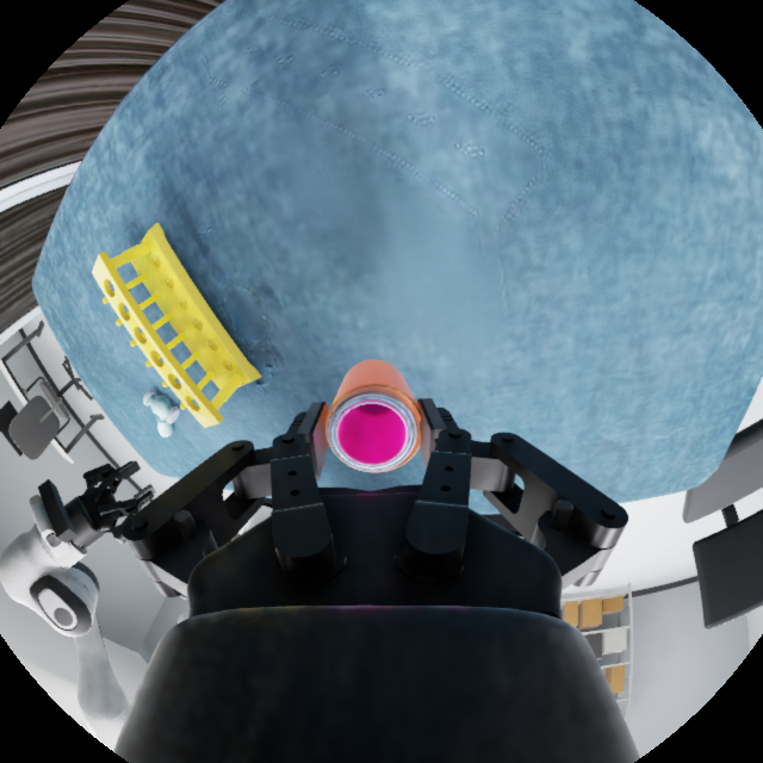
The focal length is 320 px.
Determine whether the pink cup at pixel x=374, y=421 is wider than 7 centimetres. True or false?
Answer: False
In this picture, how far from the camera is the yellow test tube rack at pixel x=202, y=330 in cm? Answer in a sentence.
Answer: The yellow test tube rack at pixel x=202, y=330 sits about 33.3 centimetres away.
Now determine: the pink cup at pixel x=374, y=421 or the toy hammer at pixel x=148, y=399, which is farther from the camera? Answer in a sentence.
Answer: The toy hammer is further.
